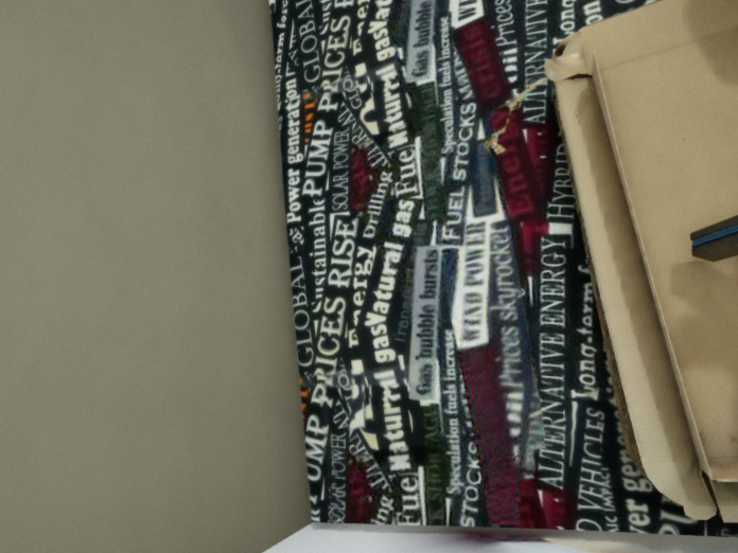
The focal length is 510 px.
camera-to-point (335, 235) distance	57cm
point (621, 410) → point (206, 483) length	35cm
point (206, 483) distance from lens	42cm
